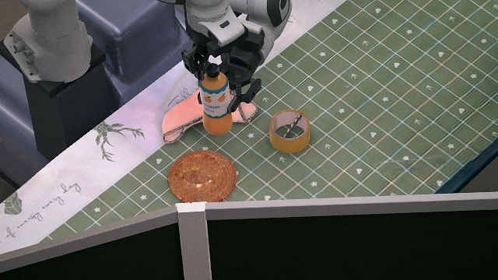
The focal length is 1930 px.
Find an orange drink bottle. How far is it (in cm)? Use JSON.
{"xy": [217, 101], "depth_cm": 419.0}
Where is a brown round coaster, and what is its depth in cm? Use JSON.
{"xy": [206, 170], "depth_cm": 433.0}
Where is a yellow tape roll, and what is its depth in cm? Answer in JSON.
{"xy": [289, 143], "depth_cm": 433.1}
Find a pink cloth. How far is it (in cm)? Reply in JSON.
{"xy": [187, 106], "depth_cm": 443.3}
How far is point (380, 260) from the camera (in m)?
3.143
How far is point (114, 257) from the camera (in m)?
3.059
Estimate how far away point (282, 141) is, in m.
4.331
